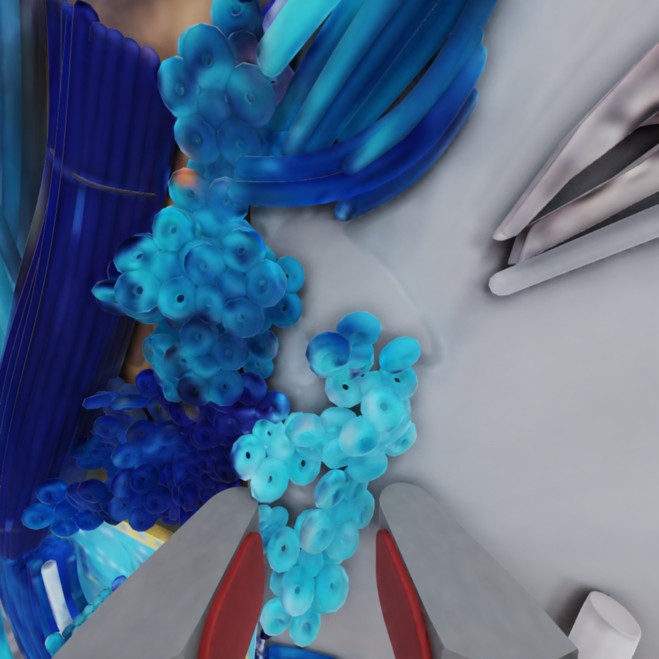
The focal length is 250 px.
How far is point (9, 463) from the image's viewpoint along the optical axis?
12.8 centimetres

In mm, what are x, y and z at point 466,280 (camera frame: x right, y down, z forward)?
(44, -16, 81)

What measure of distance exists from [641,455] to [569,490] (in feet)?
0.07

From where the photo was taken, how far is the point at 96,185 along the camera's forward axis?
0.09 metres

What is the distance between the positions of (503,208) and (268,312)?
3.24 inches

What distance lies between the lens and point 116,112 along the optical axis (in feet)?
0.30

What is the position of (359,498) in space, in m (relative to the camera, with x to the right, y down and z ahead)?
(0.012, 0.070, 0.104)

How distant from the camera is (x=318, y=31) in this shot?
0.08 metres

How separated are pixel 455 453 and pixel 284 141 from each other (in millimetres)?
120

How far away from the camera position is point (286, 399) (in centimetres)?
10.4

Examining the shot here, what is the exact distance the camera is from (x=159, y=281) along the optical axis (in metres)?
0.09

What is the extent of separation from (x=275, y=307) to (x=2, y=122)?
0.15 metres

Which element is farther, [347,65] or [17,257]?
[17,257]

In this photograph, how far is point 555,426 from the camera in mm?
82

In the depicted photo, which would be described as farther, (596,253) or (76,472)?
(76,472)

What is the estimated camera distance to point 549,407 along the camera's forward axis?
81mm

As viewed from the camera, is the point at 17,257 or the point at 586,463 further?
the point at 17,257
